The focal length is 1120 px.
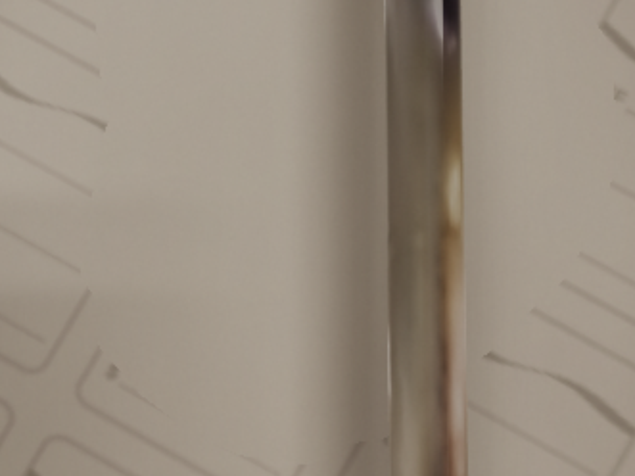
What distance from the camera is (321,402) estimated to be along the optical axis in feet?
0.438

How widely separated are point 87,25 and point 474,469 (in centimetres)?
7.2

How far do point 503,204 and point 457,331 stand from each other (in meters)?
0.028

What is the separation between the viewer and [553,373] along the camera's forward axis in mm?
131

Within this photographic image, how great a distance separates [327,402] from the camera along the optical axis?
133mm

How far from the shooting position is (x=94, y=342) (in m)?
0.137

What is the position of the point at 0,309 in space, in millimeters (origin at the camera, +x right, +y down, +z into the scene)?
(-38, 9, 138)

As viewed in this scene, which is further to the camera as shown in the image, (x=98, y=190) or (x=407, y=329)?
(x=98, y=190)

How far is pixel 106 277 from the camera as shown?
138 millimetres

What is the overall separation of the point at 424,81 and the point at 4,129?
57 mm

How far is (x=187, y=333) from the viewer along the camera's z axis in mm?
136

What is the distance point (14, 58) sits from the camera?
142mm

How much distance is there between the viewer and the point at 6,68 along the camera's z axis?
0.465 feet

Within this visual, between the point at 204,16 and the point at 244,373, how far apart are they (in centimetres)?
4.4

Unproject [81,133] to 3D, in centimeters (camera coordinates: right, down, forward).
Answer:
(-2.9, -1.3, 14.0)

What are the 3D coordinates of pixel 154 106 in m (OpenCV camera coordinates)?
(-0.020, -0.016, 0.139)

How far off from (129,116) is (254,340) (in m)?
0.032

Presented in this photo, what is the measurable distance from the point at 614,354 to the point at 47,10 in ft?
0.266

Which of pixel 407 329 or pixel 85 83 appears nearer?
pixel 407 329

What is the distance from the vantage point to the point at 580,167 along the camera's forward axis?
133 millimetres
